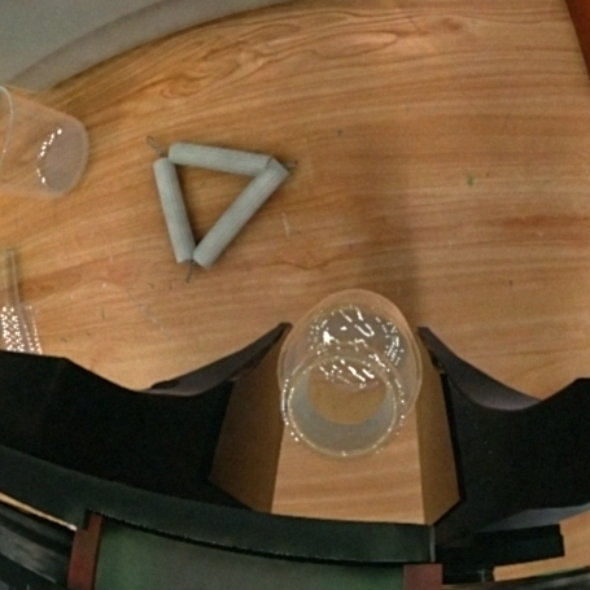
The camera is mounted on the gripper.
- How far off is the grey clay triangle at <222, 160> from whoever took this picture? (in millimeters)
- Around 180 mm.
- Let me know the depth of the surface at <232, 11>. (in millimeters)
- Close to 170 mm.
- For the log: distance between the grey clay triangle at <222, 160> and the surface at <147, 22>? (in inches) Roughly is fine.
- About 4 in apart.
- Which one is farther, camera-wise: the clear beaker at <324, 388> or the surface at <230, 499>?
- The clear beaker at <324, 388> is further away.
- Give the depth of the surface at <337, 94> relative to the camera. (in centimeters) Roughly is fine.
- It's roughly 18 cm from the lens.
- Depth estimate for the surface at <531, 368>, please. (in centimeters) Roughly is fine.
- Roughly 17 cm.
